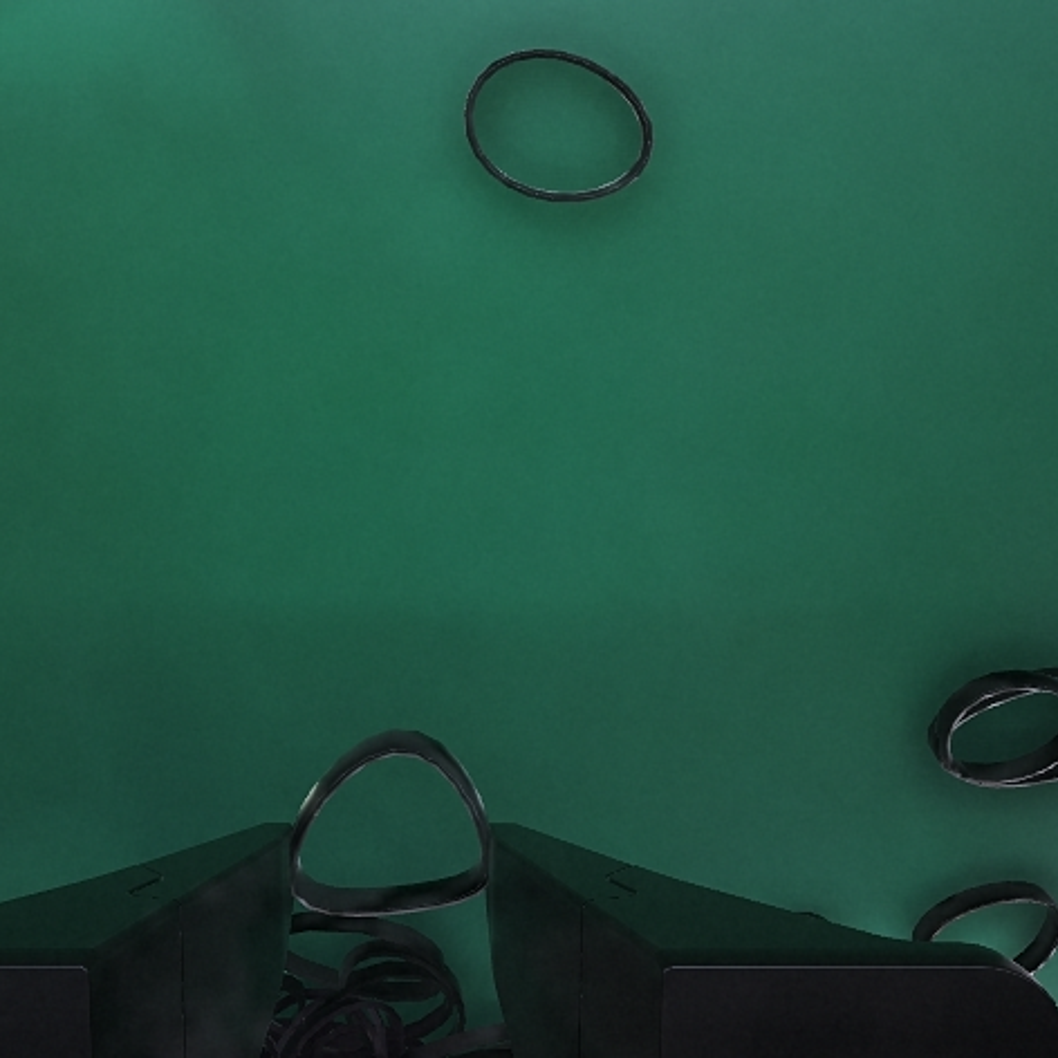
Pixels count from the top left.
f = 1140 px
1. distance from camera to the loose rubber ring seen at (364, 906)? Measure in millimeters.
Seen from the camera, the loose rubber ring seen at (364, 906) lies at a depth of 150 mm.
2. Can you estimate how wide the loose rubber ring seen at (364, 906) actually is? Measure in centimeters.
To grasp the loose rubber ring seen at (364, 906), the gripper must open about 2.4 cm.
